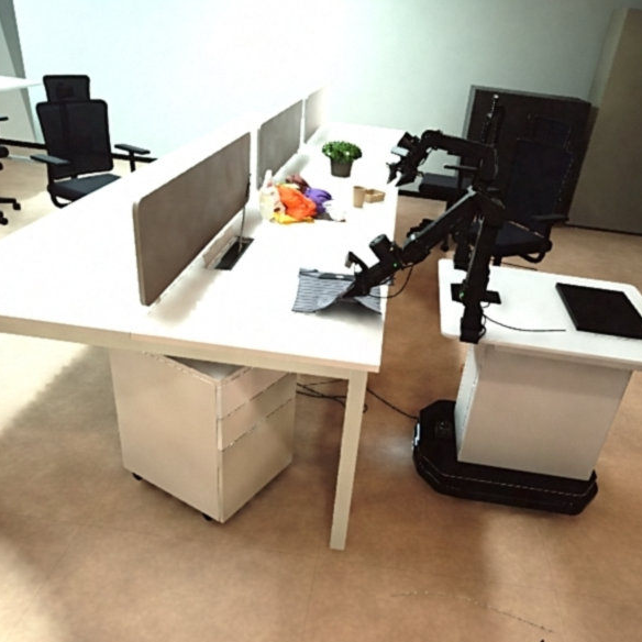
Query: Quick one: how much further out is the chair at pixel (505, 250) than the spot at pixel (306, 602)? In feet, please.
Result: 5.5 feet
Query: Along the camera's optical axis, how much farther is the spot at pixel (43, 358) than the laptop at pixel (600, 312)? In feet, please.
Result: 3.0 feet
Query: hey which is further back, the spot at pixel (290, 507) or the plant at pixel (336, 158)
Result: The plant at pixel (336, 158)
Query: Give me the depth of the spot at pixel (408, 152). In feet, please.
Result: 6.9 feet
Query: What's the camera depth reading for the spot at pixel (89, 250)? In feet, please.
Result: 7.1 feet
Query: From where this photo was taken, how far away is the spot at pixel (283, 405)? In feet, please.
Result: 6.7 feet
